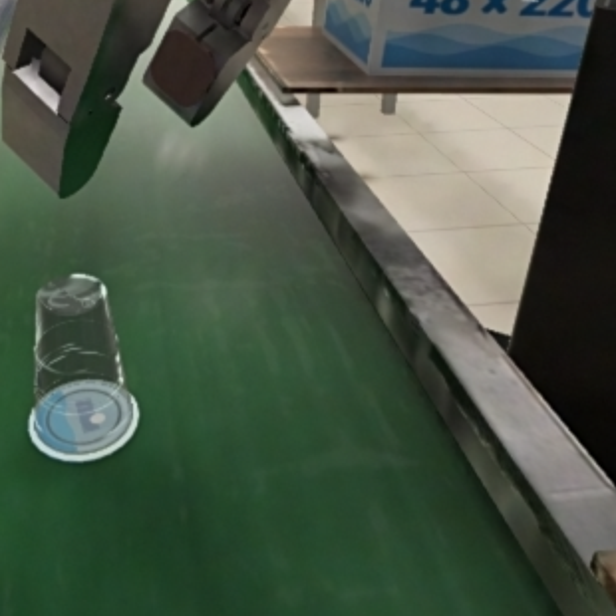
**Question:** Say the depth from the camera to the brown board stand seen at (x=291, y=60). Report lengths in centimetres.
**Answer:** 84.1 centimetres

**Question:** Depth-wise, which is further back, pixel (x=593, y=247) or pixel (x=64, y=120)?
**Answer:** pixel (x=593, y=247)

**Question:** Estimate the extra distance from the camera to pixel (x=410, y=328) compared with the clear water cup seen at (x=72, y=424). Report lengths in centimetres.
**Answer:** 10.0 centimetres

